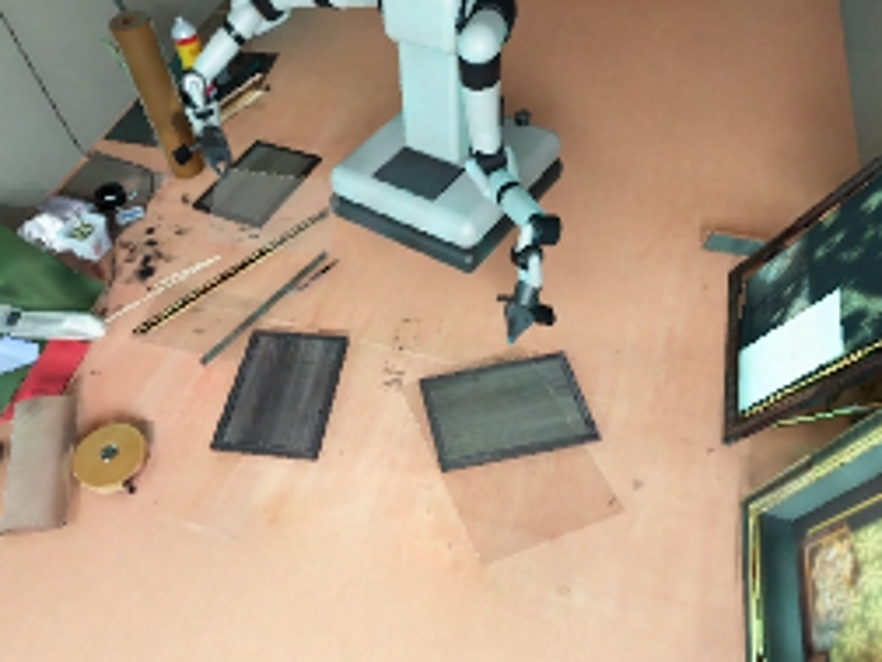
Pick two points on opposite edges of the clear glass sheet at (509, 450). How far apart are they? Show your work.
True size ~ 31.0 cm
Endpoints: (445, 480), (570, 423)
Size in the image = sqrt((570 - 445)**2 + (480 - 423)**2) = 137 px
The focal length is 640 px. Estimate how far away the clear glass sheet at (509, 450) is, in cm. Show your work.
Depth = focal length * true size / size in the image = 640 * 31.0 / 137 = 144.8 cm
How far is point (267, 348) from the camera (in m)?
1.618
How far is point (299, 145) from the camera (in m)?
2.120
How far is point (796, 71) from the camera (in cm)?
212.3
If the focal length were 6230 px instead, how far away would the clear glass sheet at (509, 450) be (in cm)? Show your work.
Depth = focal length * true size / size in the image = 6230 * 31.0 / 137 = 1409.7 cm
